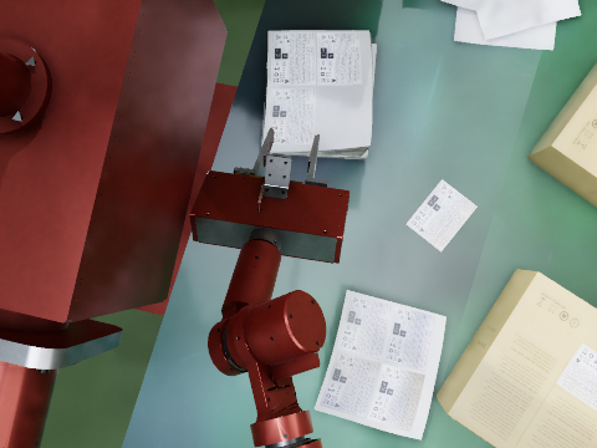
By my estimate, the surface at column 204, row 142 is 1.36 m from the camera.
Measured point to point, the white label at column 440, row 204 and the surface at column 527, row 46 are 0.26 m apart.
The distance between the lens and the labelled brown box at column 583, row 373 is 0.70 m.
